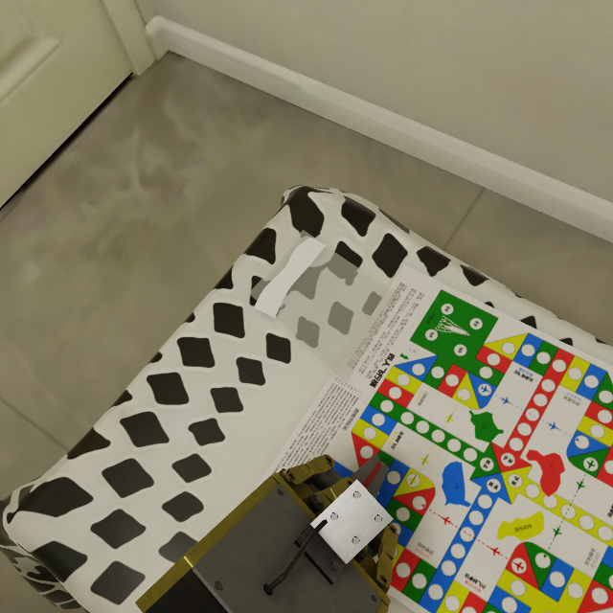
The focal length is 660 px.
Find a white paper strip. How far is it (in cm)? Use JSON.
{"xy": [311, 249], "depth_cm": 60.2}
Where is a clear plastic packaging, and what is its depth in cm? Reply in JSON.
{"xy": [341, 310], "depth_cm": 57.8}
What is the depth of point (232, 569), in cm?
29.0
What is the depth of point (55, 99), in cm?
133.8
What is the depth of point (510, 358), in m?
0.54
